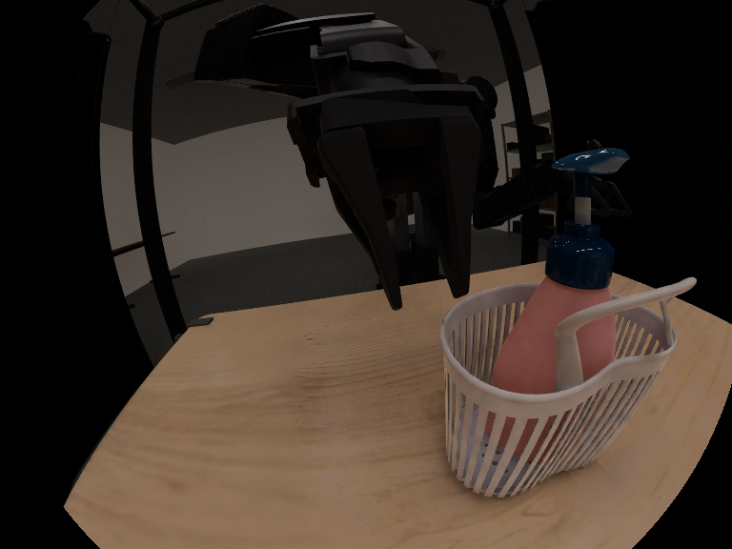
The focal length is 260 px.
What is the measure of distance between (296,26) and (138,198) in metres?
1.265

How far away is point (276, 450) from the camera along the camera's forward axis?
0.497ft

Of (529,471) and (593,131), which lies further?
(593,131)

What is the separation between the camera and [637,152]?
2.215 feet

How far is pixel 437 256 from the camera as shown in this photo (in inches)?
32.67

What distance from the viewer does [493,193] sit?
642 millimetres

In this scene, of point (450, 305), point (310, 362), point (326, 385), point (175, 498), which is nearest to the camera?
point (175, 498)

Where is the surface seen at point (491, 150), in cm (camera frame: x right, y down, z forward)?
(36.5, -36.2, 64.8)

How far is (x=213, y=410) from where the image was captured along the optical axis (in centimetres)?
18.8

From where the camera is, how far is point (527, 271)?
450mm

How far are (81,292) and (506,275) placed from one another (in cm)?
160.1

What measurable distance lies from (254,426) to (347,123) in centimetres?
21.6

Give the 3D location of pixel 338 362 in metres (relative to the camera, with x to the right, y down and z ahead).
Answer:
(-0.028, 0.090, 0.256)

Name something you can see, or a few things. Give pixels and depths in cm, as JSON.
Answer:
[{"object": "white basket", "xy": [465, 431], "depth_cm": 9.7}]

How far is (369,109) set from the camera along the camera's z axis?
0.102 m

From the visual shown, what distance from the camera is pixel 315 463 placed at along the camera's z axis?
141 millimetres

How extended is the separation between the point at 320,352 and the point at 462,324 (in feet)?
0.580

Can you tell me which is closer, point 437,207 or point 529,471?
point 529,471
